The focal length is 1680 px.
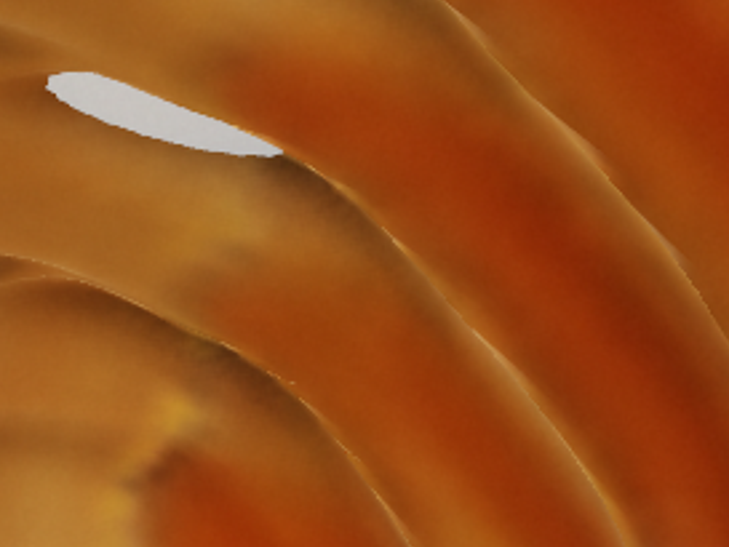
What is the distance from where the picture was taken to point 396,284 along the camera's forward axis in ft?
0.33

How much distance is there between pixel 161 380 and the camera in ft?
0.38

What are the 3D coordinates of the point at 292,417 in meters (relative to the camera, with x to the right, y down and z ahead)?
(-0.005, 0.010, 0.114)

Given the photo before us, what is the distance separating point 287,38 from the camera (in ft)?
0.28

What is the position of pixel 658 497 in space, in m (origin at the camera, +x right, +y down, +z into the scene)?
(0.013, 0.010, 0.078)

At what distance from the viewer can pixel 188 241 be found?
0.10m

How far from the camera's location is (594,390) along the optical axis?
3.18 inches

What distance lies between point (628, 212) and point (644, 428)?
1.0cm

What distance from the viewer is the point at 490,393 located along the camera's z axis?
96 mm

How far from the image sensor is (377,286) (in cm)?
10.0

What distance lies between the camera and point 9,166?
0.317 ft

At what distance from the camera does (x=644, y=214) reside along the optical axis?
6.8 centimetres

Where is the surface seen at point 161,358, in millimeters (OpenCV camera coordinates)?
(-14, 6, 114)

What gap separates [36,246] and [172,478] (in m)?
0.02

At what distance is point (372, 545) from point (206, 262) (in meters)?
0.02
